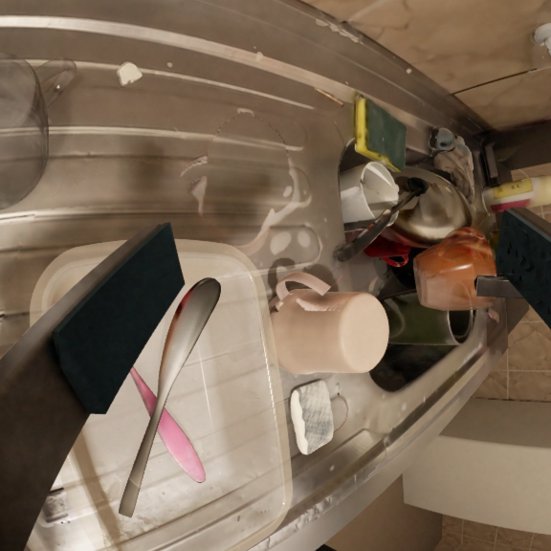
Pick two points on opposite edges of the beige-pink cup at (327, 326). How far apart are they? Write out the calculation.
Real span ≈ 7.3 cm
Edge pixels: (327, 284), (329, 371)
Span in the image = √((329 − 327)² + (371 − 284)²) = 87 px
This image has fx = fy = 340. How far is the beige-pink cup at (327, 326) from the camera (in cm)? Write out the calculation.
Depth = focal length × real span / span in the image = 340 × 7.3 / 87 = 28.5 cm
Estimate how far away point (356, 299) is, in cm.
26.7
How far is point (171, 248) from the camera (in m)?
0.091
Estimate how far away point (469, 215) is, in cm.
56.1
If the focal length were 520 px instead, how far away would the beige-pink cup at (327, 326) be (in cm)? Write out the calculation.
Depth = focal length × real span / span in the image = 520 × 7.3 / 87 = 43.6 cm
